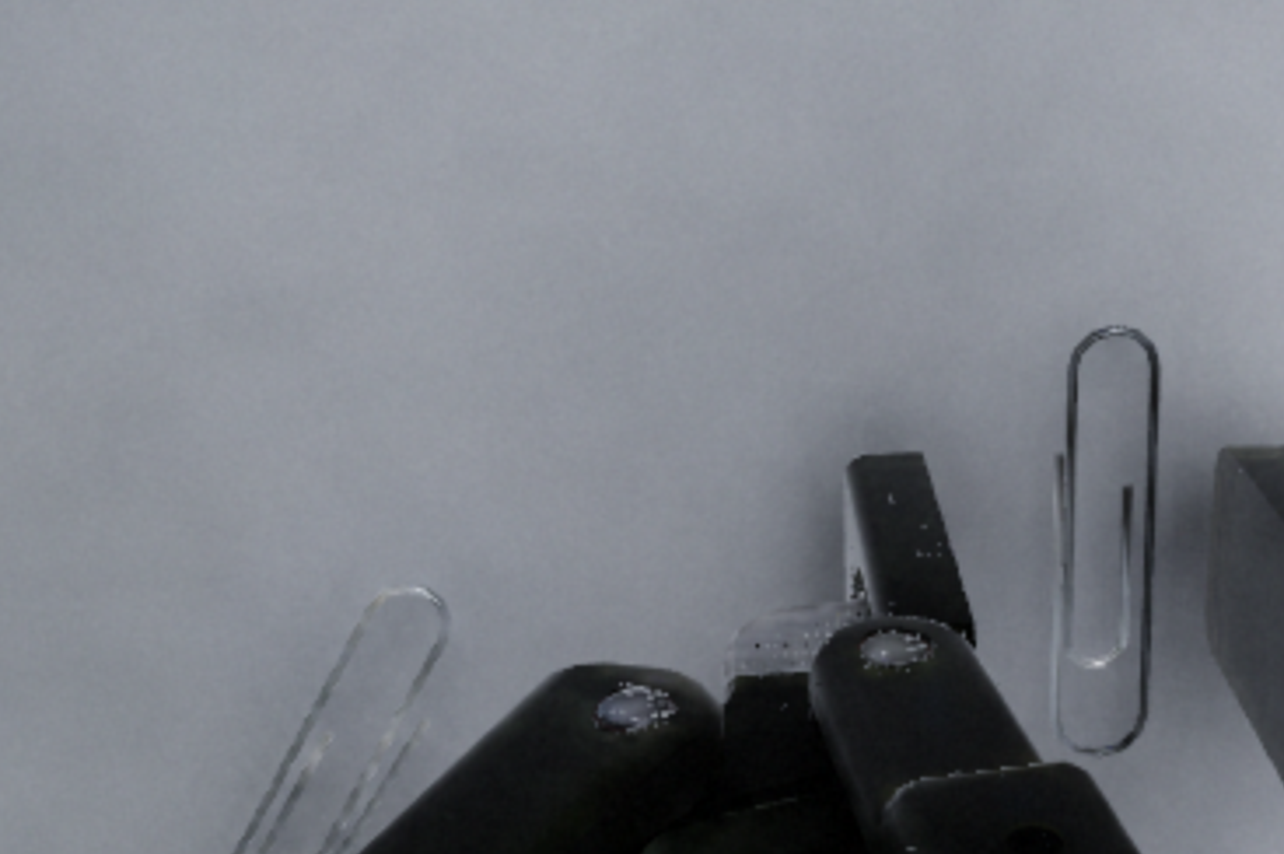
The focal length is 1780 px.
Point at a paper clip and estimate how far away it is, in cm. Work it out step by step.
Pixel: (1065, 516)
Endpoints: (1053, 539), (1154, 542)
Size in pixels = sqrt((1154 - 1053)**2 + (542 - 539)**2) = 101 px
True size ~ 1.0 cm
Depth = focal length * true size / size in pixels = 1780 * 1.0 / 101 = 17.6 cm
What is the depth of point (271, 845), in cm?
18.7
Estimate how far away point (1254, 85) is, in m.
0.166
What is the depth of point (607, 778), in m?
0.110
